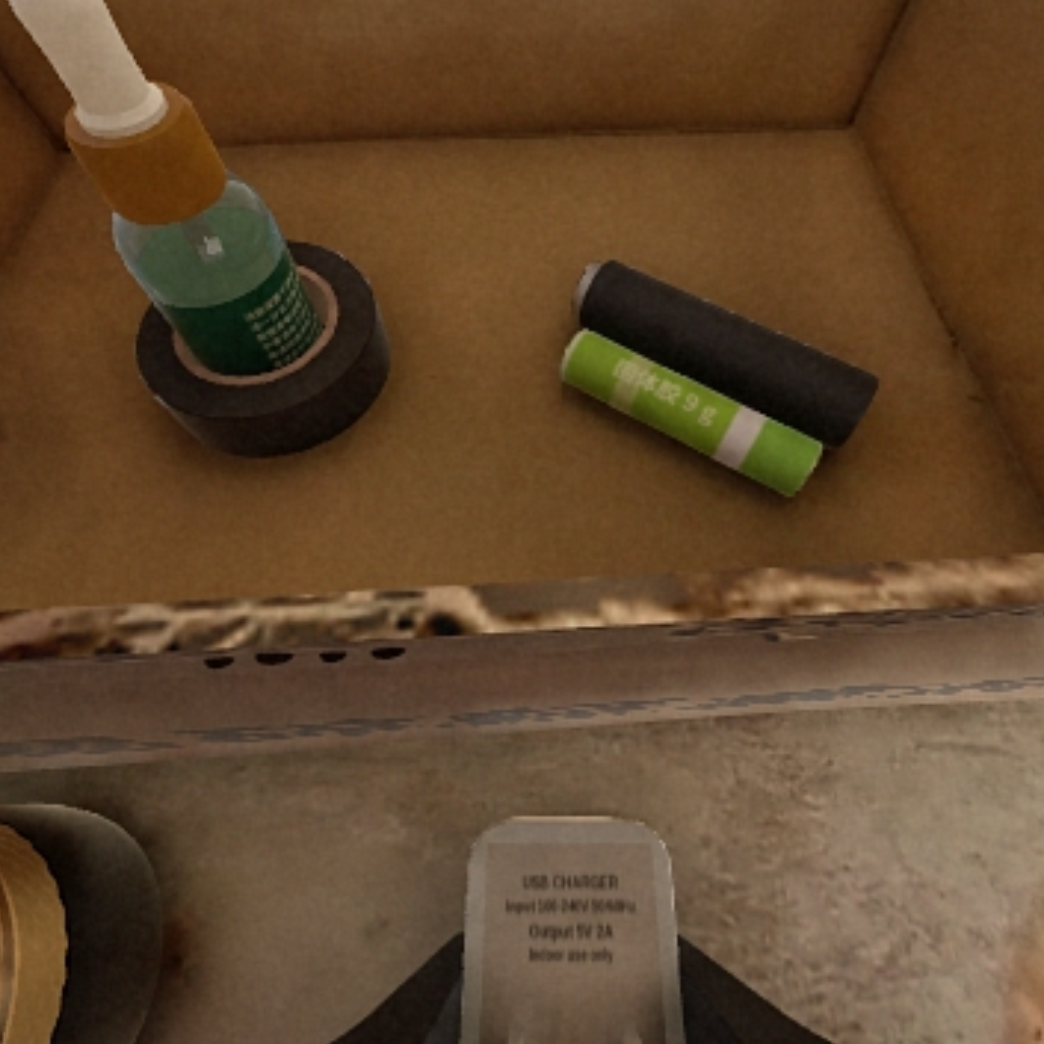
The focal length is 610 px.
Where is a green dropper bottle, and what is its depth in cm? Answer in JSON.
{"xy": [196, 276], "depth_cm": 12.1}
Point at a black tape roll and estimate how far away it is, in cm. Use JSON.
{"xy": [335, 385], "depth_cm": 14.5}
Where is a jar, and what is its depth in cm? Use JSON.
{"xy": [102, 989], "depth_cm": 9.3}
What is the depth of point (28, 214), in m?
0.20
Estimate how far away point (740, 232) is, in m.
0.20
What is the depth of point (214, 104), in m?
0.20
